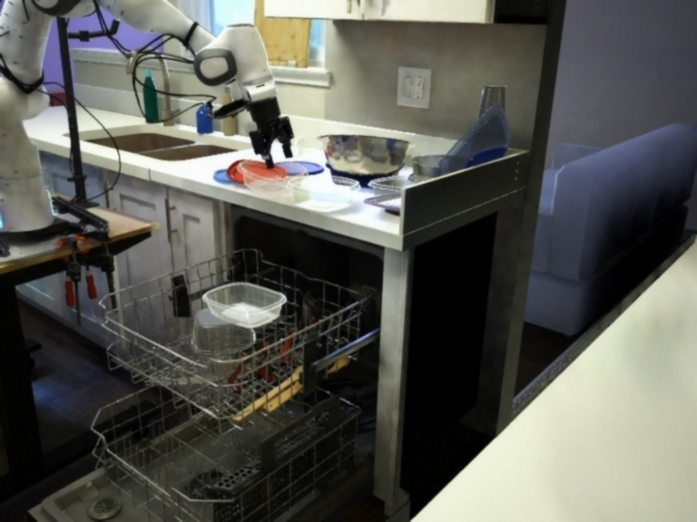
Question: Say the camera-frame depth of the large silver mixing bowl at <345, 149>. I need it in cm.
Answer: I'd estimate 176 centimeters.

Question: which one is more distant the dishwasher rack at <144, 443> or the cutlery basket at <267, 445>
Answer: The dishwasher rack is the more distant one.

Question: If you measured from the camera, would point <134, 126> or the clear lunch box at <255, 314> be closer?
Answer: the clear lunch box at <255, 314>

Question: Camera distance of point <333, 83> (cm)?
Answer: The camera is 232 centimeters from point <333, 83>.

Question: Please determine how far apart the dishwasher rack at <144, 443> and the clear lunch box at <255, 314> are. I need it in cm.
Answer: I'd say 57 centimeters.

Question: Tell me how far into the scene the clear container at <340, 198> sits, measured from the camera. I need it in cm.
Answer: Its depth is about 163 centimeters.

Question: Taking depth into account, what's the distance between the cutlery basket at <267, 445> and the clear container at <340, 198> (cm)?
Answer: Around 63 centimeters, point to point.

